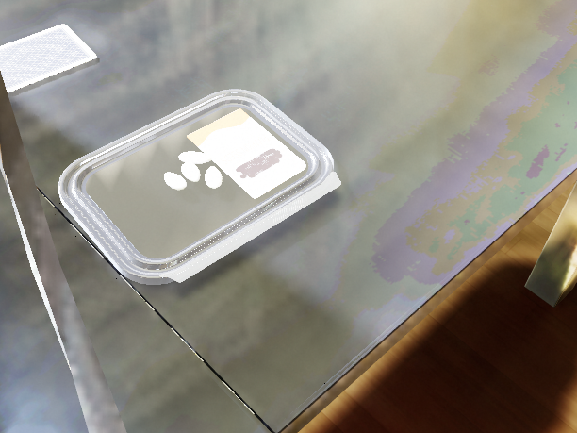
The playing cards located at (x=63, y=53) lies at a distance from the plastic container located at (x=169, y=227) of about 22.4 centimetres.
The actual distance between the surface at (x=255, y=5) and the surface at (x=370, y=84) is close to 15.2 centimetres.
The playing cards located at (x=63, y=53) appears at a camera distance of 58.0 centimetres.
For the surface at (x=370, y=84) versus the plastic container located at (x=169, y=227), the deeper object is the surface at (x=370, y=84).
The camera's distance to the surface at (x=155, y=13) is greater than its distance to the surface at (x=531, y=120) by 8.4 centimetres.
